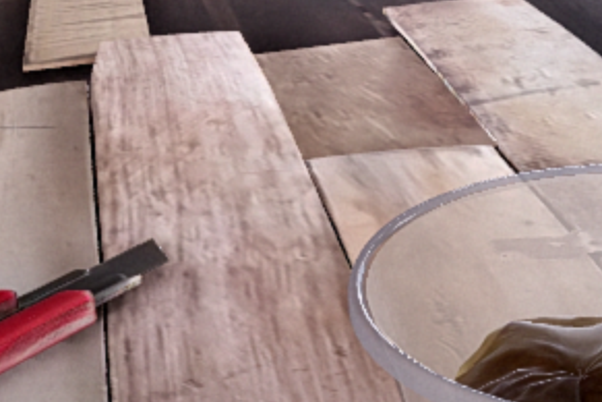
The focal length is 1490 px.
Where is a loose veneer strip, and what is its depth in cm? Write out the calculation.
Pixel: (61, 36)
Edges: (29, 13), (142, 1)
Apparent size = sqrt((142 - 29)^2 + (13 - 1)^2) = 114 px
True size ≈ 6.4 cm
Distance = focal length * true size / apparent size = 1490 * 6.4 / 114 = 83.6 cm
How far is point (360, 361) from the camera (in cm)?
40.2
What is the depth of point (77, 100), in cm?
65.5
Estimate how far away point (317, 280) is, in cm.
45.3
